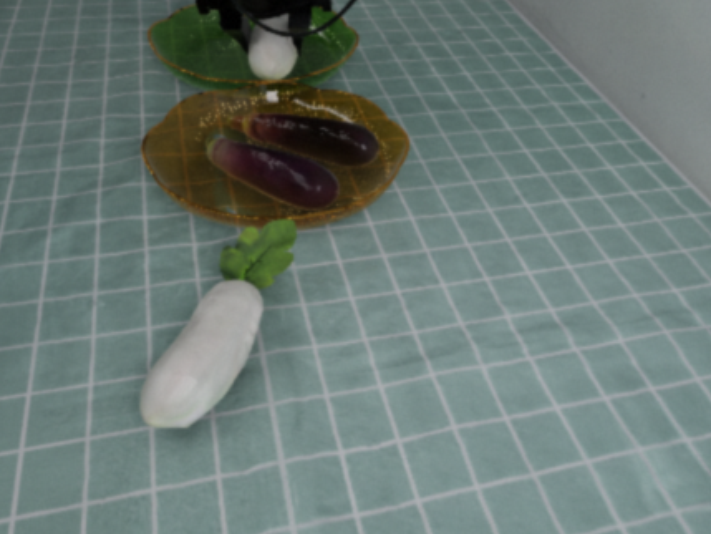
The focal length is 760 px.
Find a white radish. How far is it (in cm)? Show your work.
Position in the image: (234, 330)
Edges: (196, 308), (253, 342)
Span in the image = √((253 − 196)² + (342 − 308)²) = 66 px
Actual span ≈ 4.6 cm
Distance = focal length × actual span / span in the image = 760 × 4.6 / 66 = 53.0 cm
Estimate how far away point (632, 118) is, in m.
0.911
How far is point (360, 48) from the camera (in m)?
1.005
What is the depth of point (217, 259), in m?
0.644
